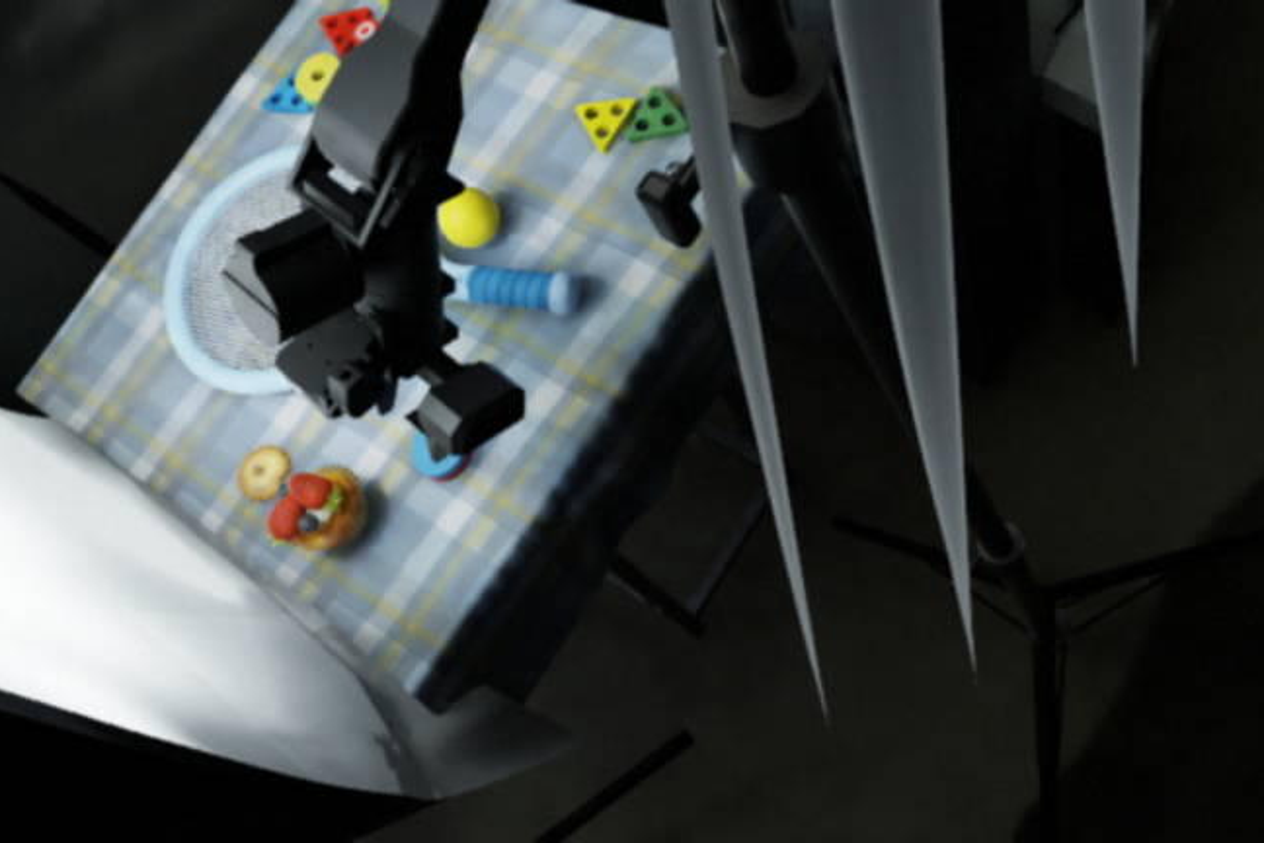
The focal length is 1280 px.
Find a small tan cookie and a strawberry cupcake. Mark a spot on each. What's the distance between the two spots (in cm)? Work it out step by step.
Small tan cookie: pixel (264, 469), depth ≈ 101.0 cm
Strawberry cupcake: pixel (324, 523), depth ≈ 92.9 cm
Gap in the image plane ≈ 7.7 cm
Depth gap = 101.0 − 92.9 = 8.1 cm
Distance = √(gap in the image plane² + depth gap²) = √(7.7² + 8.1²) = 11.2 cm
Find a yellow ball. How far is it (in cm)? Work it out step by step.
Location: (461, 217)
Edge pixels: (444, 235), (495, 203)
Span in pixels = √((495 − 444)² + (235 − 203)²) = 60 px
True span ≈ 4.7 cm
Distance from the camera = focal length × true span / span in pixels = 1280 × 4.7 / 60 = 100.3 cm
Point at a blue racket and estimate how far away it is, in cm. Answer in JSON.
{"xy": [186, 252], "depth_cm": 110.4}
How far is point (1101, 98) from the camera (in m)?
0.453
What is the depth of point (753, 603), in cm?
163.9
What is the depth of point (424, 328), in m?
0.823
